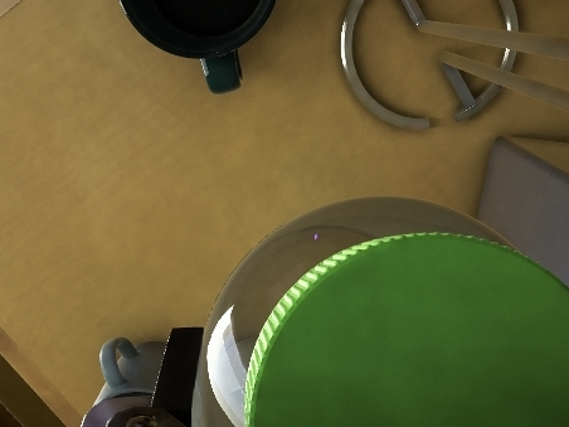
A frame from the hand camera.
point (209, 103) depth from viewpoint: 56 centimetres
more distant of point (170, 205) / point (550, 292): point (170, 205)
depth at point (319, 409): 11 centimetres
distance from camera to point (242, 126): 57 centimetres
